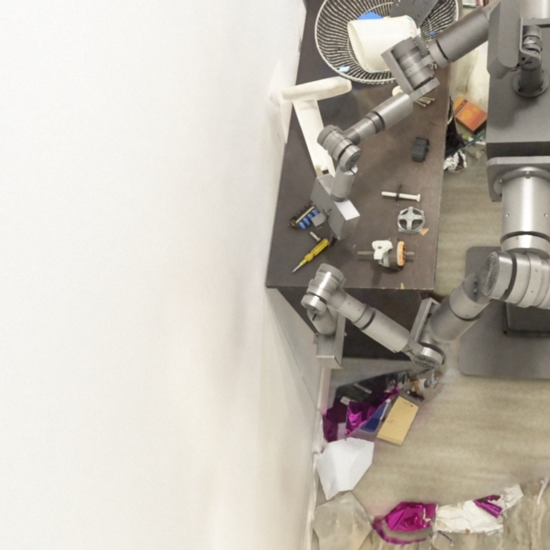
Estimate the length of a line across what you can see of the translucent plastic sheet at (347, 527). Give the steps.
True size: about 18.1 cm
Opposite edges: (319, 541), (367, 518)
Size in pixels = sqrt((367 - 319)^2 + (541 - 518)^2) = 53 px
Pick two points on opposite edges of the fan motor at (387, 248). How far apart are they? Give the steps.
True size: about 7.7 cm
Opposite edges: (381, 264), (393, 237)
Size in pixels = sqrt((393 - 381)^2 + (264 - 237)^2) = 30 px
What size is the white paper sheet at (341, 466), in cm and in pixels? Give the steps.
True size: about 19.7 cm
Opposite edges: (319, 474), (372, 456)
Size in pixels = sqrt((372 - 319)^2 + (474 - 456)^2) = 56 px
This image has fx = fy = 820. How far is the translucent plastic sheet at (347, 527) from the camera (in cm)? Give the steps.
Depth = focal length * true size / size in pixels = 820 * 18.1 / 53 = 280.0 cm
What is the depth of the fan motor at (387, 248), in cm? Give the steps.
Depth = focal length * true size / size in pixels = 820 * 7.7 / 30 = 210.5 cm
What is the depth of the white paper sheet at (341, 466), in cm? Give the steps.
Depth = focal length * true size / size in pixels = 820 * 19.7 / 56 = 288.5 cm
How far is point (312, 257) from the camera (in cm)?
228.5
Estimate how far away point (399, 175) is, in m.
2.308
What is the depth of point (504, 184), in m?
1.693
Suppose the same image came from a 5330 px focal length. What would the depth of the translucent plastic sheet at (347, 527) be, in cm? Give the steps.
Depth = focal length * true size / size in pixels = 5330 * 18.1 / 53 = 1820.2 cm
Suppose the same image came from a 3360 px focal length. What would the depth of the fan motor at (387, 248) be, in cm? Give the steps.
Depth = focal length * true size / size in pixels = 3360 * 7.7 / 30 = 862.4 cm
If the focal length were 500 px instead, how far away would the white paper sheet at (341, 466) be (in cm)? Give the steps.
Depth = focal length * true size / size in pixels = 500 * 19.7 / 56 = 175.9 cm
